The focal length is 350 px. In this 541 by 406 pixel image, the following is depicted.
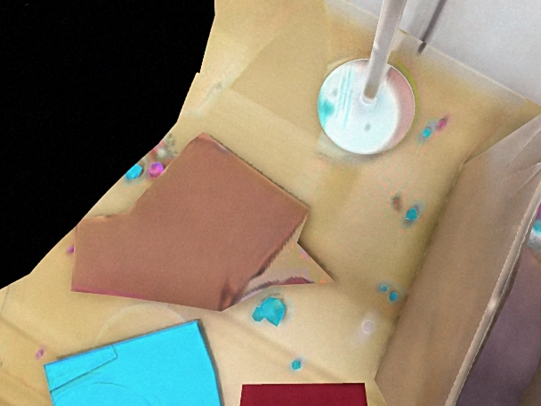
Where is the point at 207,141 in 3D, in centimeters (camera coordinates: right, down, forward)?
(-3.7, -3.9, 23.6)

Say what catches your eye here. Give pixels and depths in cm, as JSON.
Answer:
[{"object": "brown paper sheet", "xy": [222, 205], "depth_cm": 22.8}, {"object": "white stand", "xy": [353, 115], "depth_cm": 21.8}]

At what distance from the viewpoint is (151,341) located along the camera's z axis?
0.736 feet

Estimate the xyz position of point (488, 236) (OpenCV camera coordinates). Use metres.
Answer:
(0.094, 0.015, 0.135)

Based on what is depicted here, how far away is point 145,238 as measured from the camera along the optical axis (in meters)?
0.233

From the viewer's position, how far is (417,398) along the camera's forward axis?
135 millimetres

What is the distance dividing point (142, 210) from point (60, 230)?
230mm

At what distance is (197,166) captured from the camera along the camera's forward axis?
9.24 inches

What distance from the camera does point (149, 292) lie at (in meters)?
0.226

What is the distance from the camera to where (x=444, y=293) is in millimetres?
159

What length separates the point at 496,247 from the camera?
125 mm

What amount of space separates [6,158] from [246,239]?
0.204 meters

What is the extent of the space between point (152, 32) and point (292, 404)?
0.348 ft

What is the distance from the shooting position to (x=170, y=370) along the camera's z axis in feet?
0.725
